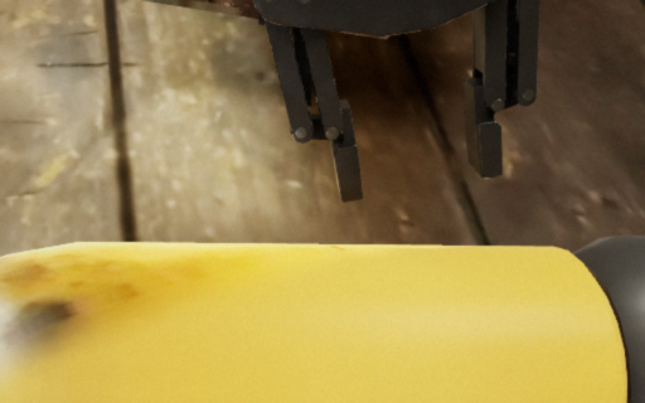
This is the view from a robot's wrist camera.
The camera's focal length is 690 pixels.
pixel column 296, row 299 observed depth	8 inches
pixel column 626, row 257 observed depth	9 inches
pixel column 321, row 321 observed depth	8 inches
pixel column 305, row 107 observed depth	9 inches
